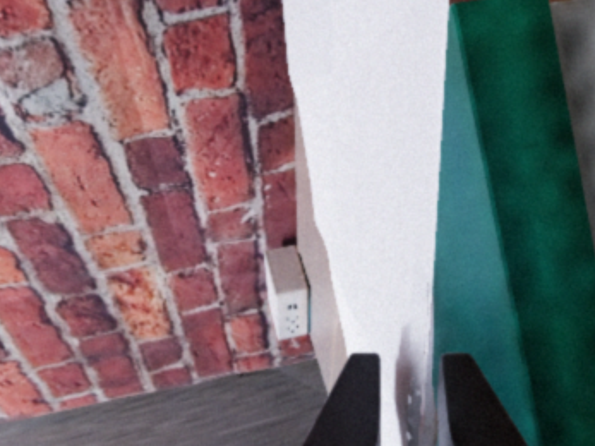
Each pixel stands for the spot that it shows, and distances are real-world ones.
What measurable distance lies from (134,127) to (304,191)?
0.640 feet

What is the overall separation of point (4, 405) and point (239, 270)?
42.0 cm

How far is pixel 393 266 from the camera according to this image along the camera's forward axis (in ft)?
0.367

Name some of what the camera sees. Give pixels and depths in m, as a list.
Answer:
- white rectangular sheet (386, 24): 0.126 m
- white power outlet box (276, 263): 1.007 m

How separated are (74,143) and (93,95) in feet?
0.213

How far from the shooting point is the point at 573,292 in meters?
0.134

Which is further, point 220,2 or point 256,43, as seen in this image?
point 256,43

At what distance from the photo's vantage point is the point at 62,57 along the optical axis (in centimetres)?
68.2

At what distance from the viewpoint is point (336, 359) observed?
907 millimetres

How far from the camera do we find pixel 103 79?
0.716 m

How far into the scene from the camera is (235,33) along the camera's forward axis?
2.336ft

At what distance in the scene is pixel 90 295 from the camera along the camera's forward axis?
3.372 feet

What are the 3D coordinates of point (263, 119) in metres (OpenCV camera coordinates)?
(-0.034, -0.107, 0.813)

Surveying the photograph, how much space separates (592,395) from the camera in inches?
5.29

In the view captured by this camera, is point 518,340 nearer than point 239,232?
Yes

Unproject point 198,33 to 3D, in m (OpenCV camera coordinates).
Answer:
(-0.085, -0.165, 0.697)

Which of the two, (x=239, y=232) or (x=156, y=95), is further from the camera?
(x=239, y=232)

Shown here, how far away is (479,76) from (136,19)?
575 mm
